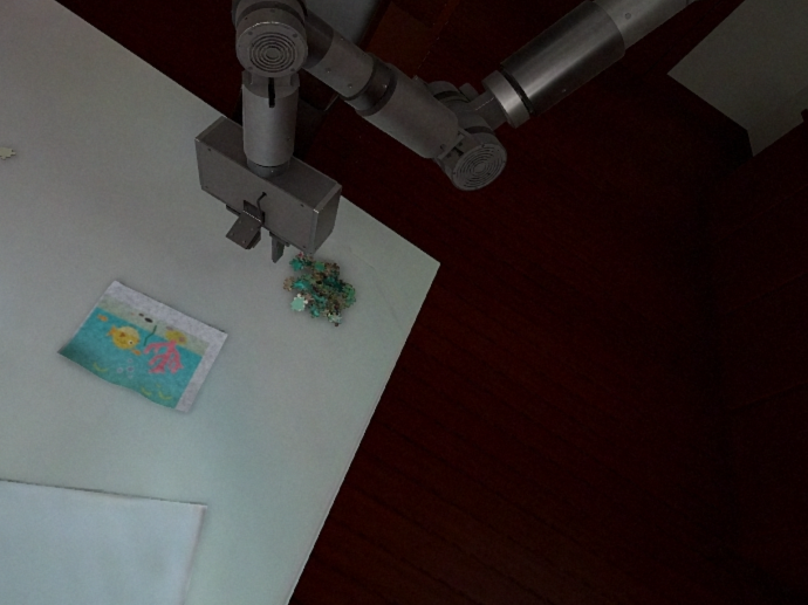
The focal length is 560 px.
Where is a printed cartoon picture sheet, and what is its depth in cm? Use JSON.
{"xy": [178, 358], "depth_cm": 62.6}
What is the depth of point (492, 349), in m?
1.832
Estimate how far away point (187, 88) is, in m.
1.902
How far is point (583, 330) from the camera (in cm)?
207.5
